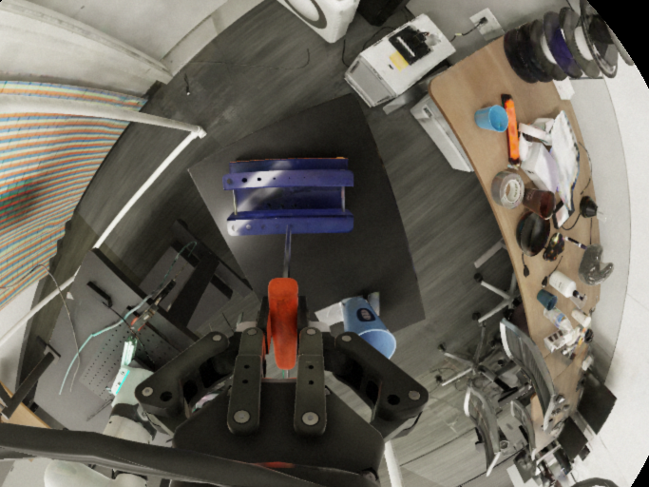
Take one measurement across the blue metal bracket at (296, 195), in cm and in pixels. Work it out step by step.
True span ≈ 19.6 cm
Opposite edges: (232, 197), (344, 194)
Apparent span = √((344 - 232)² + (197 - 194)²) = 112 px
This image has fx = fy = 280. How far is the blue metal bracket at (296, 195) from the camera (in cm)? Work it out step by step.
Depth = focal length · true span / apparent span = 280 · 19.6 / 112 = 49.0 cm
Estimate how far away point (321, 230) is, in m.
0.407
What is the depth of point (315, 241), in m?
0.501
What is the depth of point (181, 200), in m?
1.406
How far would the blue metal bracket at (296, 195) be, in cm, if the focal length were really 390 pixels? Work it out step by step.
Depth = focal length · true span / apparent span = 390 · 19.6 / 112 = 68.3 cm
